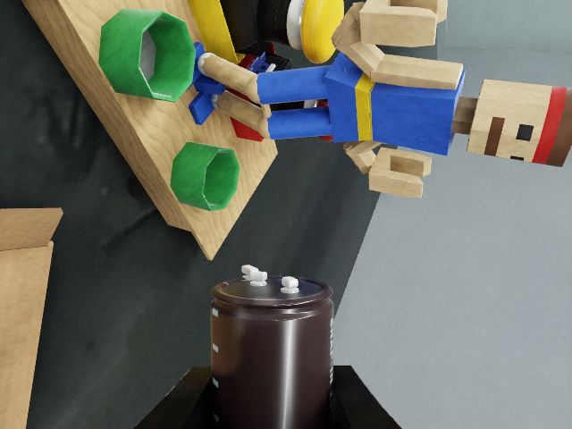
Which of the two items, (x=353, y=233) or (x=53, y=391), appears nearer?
(x=53, y=391)

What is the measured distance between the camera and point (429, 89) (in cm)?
18.3

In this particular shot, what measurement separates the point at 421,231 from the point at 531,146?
0.640 meters

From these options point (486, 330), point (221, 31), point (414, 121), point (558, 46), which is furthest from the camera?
point (558, 46)

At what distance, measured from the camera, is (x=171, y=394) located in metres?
0.095

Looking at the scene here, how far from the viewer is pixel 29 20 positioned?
0.178 m

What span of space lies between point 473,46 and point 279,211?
2.559 feet

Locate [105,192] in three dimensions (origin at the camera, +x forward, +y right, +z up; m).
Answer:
(0.233, -0.096, 0.012)

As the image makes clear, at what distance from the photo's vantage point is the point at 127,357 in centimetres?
28.1

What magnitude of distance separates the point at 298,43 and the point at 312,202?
1.008ft

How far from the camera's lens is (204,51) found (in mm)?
238

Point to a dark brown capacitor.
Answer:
[265,346]

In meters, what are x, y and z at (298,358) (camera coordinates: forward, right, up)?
(0.091, 0.003, -0.030)

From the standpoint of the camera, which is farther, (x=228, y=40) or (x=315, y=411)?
(x=228, y=40)

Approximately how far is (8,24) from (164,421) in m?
0.166

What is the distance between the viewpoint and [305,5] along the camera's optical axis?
20.8cm

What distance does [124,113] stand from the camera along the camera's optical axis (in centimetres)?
20.4

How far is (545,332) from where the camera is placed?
661 mm
